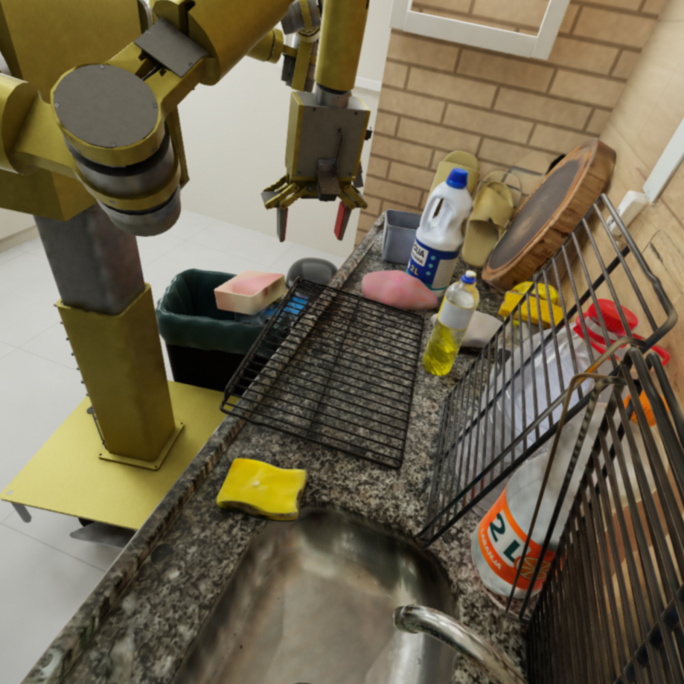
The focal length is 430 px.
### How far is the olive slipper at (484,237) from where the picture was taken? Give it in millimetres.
1191

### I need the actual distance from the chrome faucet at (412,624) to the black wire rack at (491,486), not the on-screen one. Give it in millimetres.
176

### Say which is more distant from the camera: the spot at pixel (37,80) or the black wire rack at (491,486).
spot at pixel (37,80)

